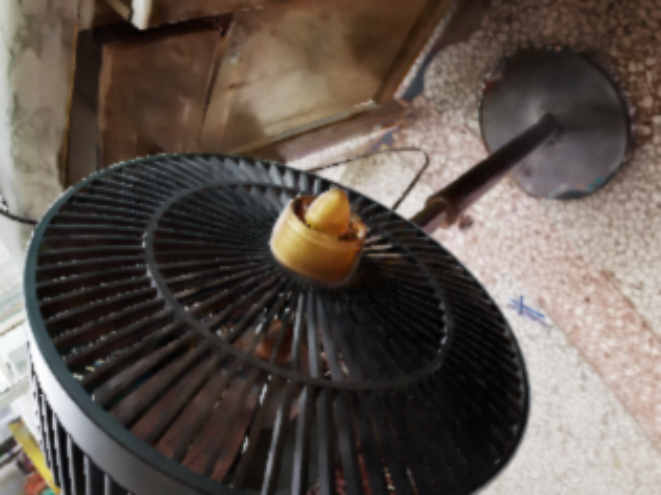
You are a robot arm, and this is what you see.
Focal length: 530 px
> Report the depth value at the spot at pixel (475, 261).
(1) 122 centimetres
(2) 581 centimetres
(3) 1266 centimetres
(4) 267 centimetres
1
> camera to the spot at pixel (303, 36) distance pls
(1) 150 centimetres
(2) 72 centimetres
2
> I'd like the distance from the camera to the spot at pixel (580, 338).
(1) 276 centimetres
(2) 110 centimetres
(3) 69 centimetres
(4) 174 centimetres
2
